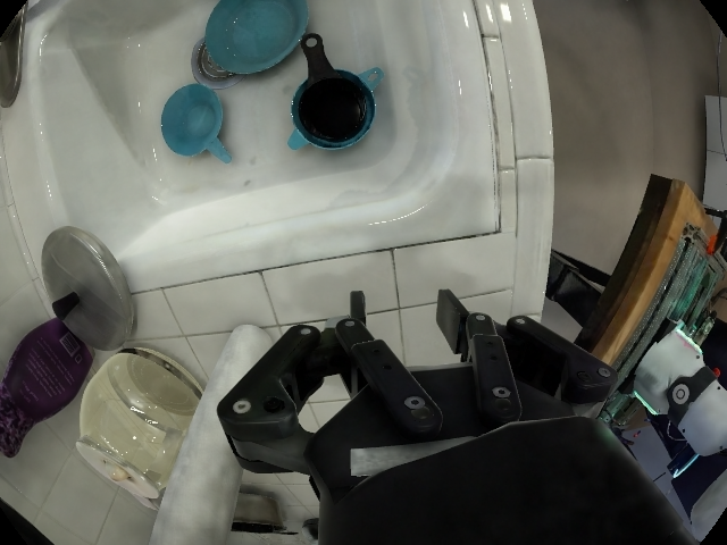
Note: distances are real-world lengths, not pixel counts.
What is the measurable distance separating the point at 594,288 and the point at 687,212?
0.842ft

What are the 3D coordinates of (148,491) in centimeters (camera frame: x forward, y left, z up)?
(18.6, 21.6, -22.0)

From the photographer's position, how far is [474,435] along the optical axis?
0.066 metres

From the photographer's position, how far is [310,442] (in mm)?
69

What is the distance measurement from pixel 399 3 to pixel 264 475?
2.160 feet

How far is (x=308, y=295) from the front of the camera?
0.832ft

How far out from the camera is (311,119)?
13.90 inches

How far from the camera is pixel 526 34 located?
0.160 m

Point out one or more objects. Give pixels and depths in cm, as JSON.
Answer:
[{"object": "round pot lid", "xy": [72, 288], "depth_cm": 21.3}, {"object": "black measuring cup", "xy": [342, 105], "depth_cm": 34.6}, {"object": "blue bowl", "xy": [193, 115], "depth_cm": 33.9}]

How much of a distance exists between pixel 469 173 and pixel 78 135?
1.475ft

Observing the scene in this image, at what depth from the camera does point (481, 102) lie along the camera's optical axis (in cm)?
18.9

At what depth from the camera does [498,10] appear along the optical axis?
0.505 feet

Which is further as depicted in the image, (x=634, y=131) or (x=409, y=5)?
(x=634, y=131)

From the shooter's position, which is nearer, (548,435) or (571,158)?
(548,435)

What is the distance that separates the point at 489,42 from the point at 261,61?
0.296m

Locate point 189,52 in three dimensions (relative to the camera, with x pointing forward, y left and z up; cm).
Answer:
(29.9, 25.5, 32.1)

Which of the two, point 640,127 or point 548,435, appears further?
point 640,127

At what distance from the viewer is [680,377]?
0.271 m
